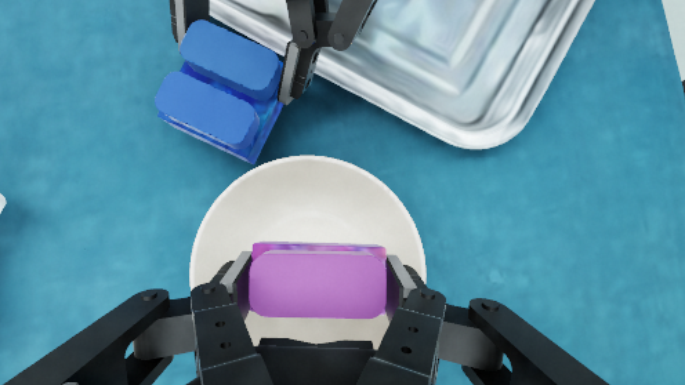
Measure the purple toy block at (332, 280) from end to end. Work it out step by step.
Real size ≈ 5.6 cm
Edges: (248, 280), (386, 280)
Size in the image = 386 − 248 = 138 px
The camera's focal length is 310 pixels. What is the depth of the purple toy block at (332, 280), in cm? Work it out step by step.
Depth = focal length × real size / size in the image = 310 × 5.6 / 138 = 12.6 cm
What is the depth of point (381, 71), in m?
0.214
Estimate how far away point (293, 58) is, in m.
0.164
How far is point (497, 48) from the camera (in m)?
0.213
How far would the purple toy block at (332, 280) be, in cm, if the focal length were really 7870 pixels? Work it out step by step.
Depth = focal length × real size / size in the image = 7870 × 5.6 / 138 = 319.4 cm
